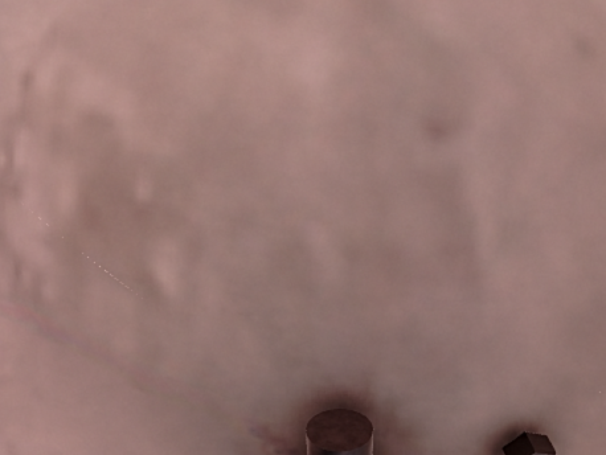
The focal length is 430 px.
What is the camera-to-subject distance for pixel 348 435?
0.09 metres

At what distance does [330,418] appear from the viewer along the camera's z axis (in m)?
0.10

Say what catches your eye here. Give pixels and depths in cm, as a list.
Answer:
- dark nut (521, 451): 9.9 cm

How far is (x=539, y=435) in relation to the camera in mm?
103

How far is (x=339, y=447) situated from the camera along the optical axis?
3.56 inches

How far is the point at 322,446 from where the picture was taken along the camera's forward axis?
0.09 meters

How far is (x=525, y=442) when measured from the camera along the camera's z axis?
10.0cm
